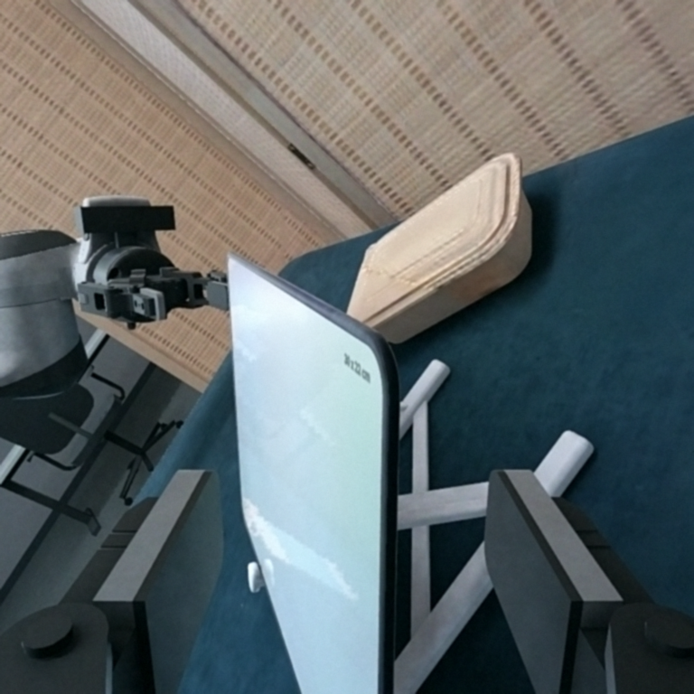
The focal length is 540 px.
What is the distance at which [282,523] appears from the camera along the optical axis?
297 mm

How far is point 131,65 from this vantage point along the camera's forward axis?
1.034 m

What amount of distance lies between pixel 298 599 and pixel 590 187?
340mm

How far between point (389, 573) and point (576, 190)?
13.74 inches

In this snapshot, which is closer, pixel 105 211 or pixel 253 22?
pixel 105 211

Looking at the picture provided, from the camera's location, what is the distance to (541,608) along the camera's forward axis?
7.7 centimetres

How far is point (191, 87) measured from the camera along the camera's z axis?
0.938m

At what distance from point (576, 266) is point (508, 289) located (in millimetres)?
55

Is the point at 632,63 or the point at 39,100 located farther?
the point at 39,100

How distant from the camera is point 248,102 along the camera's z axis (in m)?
0.667

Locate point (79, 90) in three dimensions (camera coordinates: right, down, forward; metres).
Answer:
(-0.505, -0.482, 1.017)

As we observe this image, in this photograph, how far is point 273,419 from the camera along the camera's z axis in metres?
0.294

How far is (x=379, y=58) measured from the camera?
60.6cm

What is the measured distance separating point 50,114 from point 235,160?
347 millimetres

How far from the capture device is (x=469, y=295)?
41.2 cm

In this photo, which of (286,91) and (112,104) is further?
(112,104)

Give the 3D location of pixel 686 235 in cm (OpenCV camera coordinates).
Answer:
(19.0, -6.3, 30.3)
